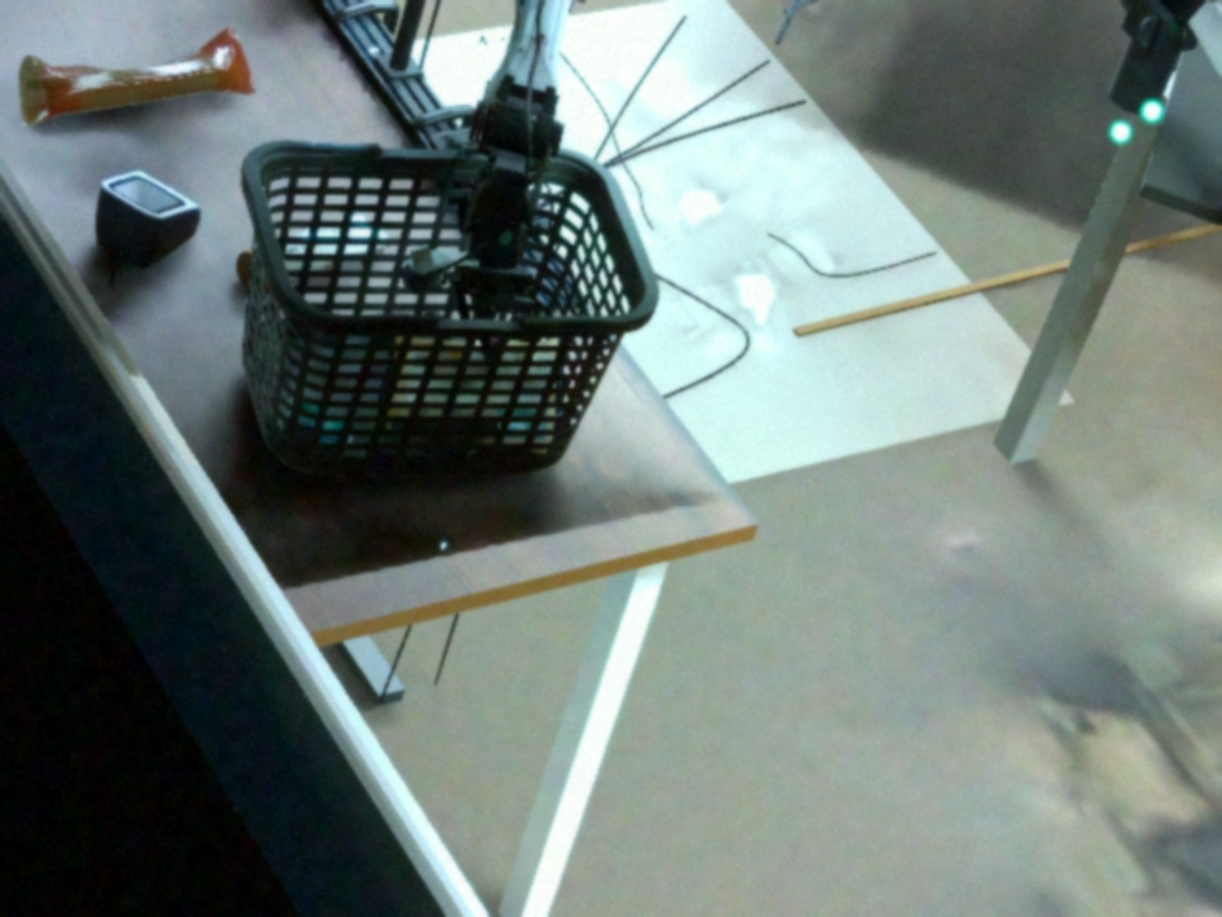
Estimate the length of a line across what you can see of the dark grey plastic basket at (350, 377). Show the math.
True size ≈ 45.2 cm
Edge pixels: (246, 308), (654, 308)
Size in the image = 654 - 246 = 408 px
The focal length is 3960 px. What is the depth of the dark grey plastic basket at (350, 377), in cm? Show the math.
Depth = focal length × true size / size in the image = 3960 × 45.2 / 408 = 438.7 cm
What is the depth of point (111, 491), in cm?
375.6
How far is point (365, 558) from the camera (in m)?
4.30
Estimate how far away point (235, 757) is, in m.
3.54
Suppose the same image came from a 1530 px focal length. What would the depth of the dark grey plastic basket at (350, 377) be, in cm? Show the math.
Depth = focal length × true size / size in the image = 1530 × 45.2 / 408 = 169.5 cm
